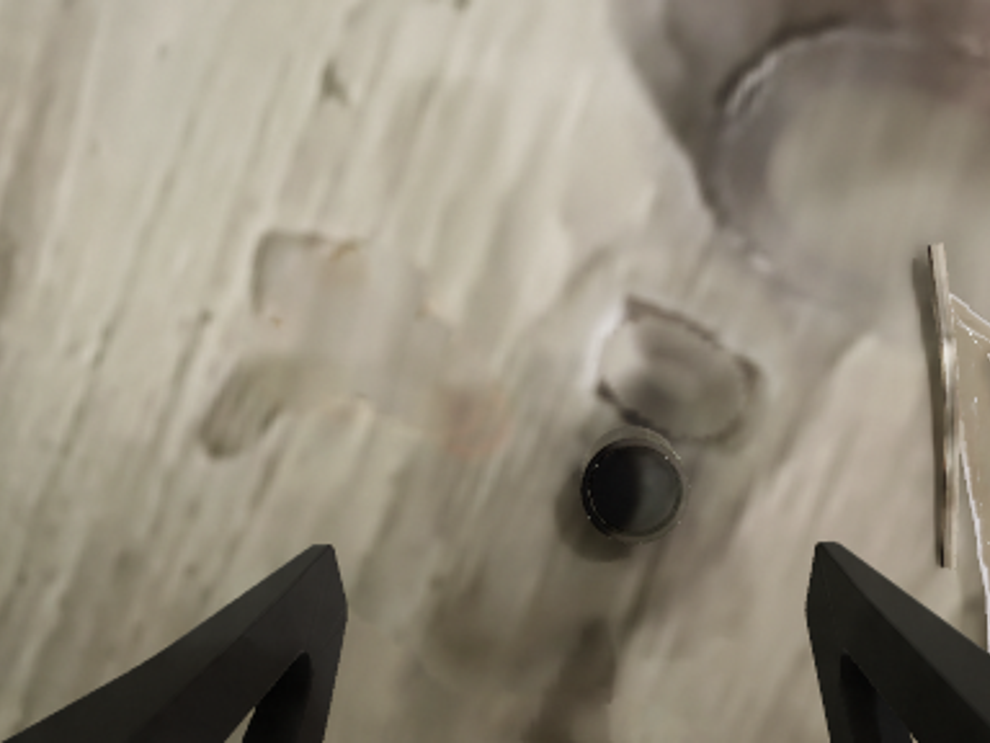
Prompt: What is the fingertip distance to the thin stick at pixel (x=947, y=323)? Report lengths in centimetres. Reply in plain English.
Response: The separation between the fingertips and the thin stick at pixel (x=947, y=323) measures 11.5 centimetres.

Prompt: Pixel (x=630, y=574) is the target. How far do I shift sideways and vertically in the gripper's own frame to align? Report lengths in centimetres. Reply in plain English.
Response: The sideways and vertical offset from the gripper's axis to pixel (x=630, y=574) is 1.5 centimetres to the right and 5.7 centimetres down.

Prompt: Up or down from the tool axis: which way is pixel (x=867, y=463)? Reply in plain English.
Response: In the gripper's frame, the vertical direction toward pixel (x=867, y=463) is down.

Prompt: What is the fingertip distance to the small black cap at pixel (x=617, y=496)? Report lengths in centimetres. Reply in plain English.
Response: The separation between the fingertips and the small black cap at pixel (x=617, y=496) measures 6.2 centimetres.

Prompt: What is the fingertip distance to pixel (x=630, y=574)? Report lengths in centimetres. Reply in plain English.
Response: The separation between the fingertips and pixel (x=630, y=574) measures 8.3 centimetres.

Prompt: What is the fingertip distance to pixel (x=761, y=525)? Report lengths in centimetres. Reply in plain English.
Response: The separation between the fingertips and pixel (x=761, y=525) measures 9.0 centimetres.

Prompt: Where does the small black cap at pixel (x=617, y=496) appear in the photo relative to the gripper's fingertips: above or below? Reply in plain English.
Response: The small black cap at pixel (x=617, y=496) appears above the gripper's fingertips in the photo.

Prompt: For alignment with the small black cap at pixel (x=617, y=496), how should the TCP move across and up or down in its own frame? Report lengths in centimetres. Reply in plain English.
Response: To line the gripper up with the small black cap at pixel (x=617, y=496) in its own frame, it should move 1.0 centimetres to the right and 2.9 centimetres down.

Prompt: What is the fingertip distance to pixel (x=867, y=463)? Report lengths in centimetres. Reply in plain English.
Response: The separation between the fingertips and pixel (x=867, y=463) measures 10.4 centimetres.

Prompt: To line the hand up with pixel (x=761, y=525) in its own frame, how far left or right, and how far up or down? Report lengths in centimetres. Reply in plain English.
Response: To center pixel (x=761, y=525) on the tool axis, the gripper moves 4.6 centimetres to the right and 4.4 centimetres down.

